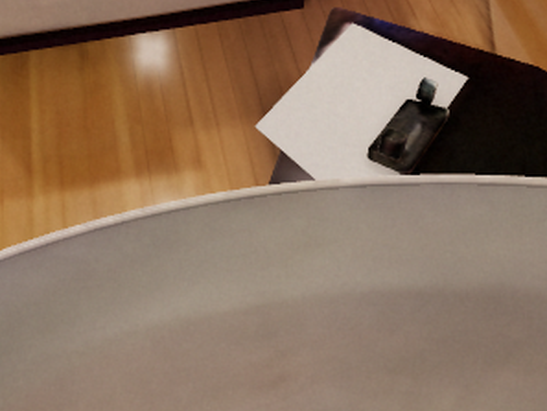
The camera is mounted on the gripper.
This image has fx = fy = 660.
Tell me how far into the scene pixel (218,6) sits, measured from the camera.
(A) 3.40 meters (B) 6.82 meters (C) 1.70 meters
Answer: (C) 1.70 meters
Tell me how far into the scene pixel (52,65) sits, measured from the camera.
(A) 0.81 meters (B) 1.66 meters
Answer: (B) 1.66 meters
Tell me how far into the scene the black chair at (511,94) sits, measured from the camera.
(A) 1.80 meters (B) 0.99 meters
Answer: (B) 0.99 meters
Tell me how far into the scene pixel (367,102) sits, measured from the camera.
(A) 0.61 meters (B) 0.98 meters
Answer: (B) 0.98 meters
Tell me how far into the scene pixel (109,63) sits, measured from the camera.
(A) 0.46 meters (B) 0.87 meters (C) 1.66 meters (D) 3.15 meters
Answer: (C) 1.66 meters
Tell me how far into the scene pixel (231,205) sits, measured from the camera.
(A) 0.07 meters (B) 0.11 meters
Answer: (B) 0.11 meters
